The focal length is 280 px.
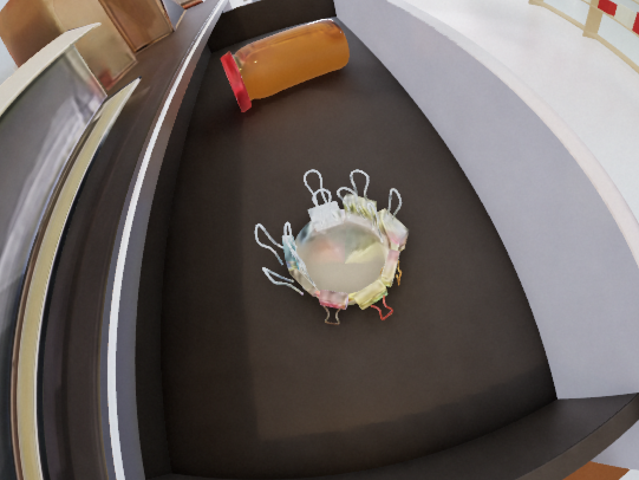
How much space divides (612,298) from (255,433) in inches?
7.99

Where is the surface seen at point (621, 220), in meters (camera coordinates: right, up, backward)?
(0.123, 0.009, -0.068)

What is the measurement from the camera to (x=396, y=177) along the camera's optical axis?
0.701 ft

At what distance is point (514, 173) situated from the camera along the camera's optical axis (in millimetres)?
139

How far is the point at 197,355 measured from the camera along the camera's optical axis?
0.17 metres

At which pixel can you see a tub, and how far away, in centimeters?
(327,267), 18.7 centimeters

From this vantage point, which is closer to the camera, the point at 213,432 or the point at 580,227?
the point at 580,227

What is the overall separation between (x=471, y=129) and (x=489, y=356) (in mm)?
153

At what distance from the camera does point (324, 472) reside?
12.4 centimetres

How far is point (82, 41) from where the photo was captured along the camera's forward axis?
0.468 ft

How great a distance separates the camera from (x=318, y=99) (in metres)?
0.29

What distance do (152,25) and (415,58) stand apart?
29.3 cm

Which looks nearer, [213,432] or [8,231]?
[8,231]

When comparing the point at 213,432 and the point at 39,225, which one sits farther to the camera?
the point at 213,432

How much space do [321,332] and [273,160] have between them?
15.9 cm

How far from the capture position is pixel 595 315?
0.281ft

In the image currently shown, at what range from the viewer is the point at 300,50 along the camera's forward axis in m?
0.25

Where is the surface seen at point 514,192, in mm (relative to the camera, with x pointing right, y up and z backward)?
(120, 30, -144)
